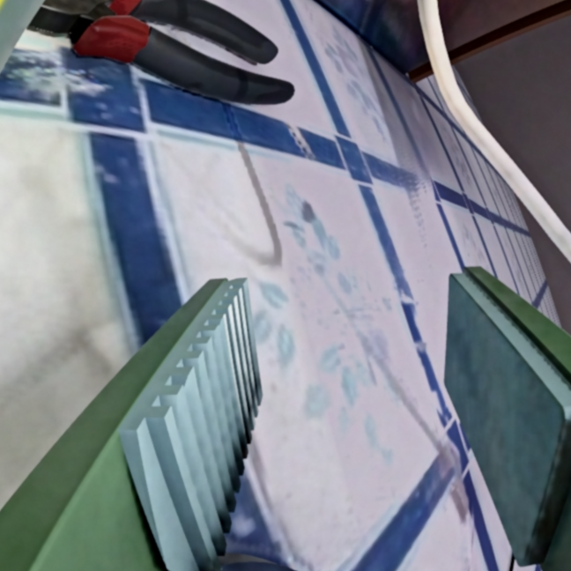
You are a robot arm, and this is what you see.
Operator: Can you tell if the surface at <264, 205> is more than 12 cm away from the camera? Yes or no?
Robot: yes
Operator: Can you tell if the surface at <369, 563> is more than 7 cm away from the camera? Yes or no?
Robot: yes
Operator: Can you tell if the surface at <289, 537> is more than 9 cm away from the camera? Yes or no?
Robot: yes
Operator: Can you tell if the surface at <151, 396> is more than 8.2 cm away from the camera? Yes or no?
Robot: no
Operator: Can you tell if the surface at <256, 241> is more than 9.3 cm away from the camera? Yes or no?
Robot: yes
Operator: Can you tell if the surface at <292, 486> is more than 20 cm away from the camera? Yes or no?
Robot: no
